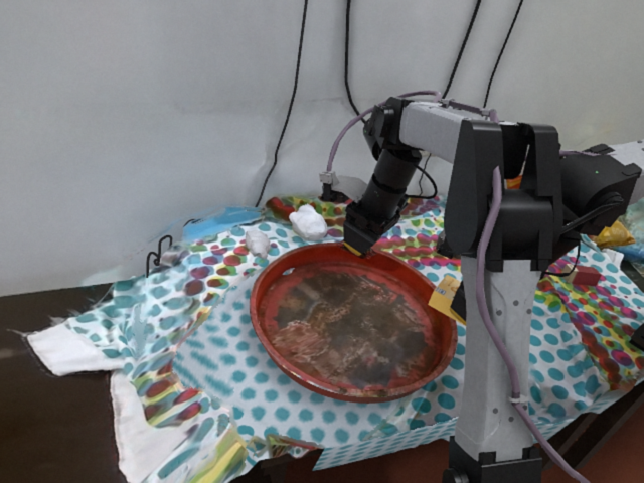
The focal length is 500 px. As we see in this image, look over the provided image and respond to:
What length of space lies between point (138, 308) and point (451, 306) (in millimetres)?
545

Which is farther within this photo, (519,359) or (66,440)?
(66,440)

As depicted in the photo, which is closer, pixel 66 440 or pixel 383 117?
pixel 383 117

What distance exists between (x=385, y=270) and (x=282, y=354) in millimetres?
282

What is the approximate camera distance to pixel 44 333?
88.5 cm

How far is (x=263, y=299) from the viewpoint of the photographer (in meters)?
0.827

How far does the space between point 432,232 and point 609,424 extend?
59.9 centimetres

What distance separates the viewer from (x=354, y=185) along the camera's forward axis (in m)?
0.796

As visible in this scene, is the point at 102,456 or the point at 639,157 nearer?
the point at 639,157

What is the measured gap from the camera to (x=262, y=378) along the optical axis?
2.342 ft

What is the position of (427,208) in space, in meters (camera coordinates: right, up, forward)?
(0.236, 0.073, 1.112)

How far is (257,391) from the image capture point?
696 mm

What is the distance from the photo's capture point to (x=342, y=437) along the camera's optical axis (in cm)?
66.1

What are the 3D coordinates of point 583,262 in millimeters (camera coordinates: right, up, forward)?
(557, -44, 1058)

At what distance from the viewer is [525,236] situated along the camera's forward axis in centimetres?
46.0

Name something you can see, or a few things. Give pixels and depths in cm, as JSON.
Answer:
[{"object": "dark red small box", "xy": [592, 279], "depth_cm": 98.6}, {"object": "red round tray", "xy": [344, 307], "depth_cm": 84.3}]

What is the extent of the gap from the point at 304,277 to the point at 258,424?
0.978 ft

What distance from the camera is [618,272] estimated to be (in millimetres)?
1045
